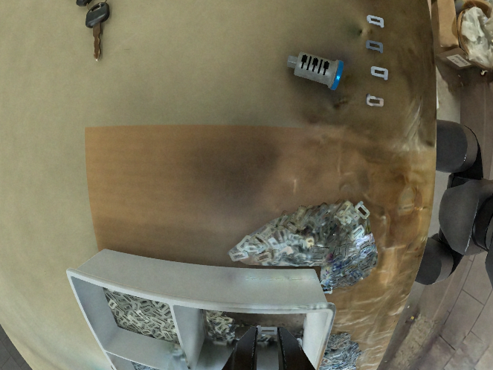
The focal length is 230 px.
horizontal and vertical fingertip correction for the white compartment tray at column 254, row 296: 0.007 metres to the left / 0.017 metres up
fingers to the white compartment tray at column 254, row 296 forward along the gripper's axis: 0.009 metres
